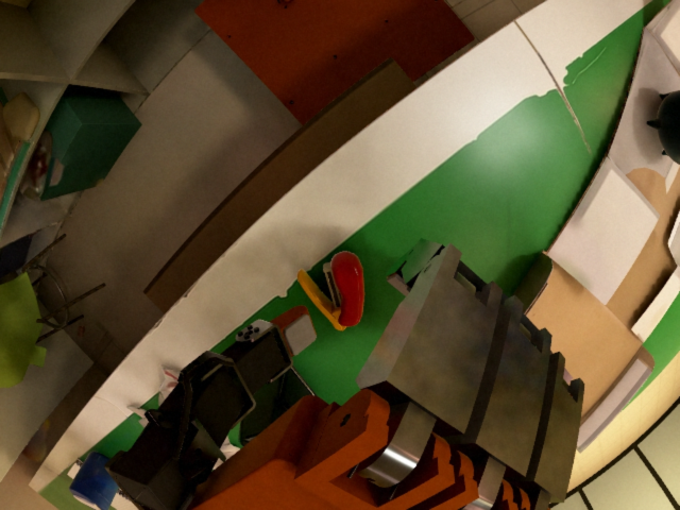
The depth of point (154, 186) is 115 cm.
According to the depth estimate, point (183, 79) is 101 cm from the camera.
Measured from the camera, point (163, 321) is 27 cm away.
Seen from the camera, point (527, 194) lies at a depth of 23 cm.
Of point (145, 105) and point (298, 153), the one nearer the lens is point (298, 153).
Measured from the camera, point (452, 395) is 8 cm away.
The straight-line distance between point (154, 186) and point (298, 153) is 110 cm.
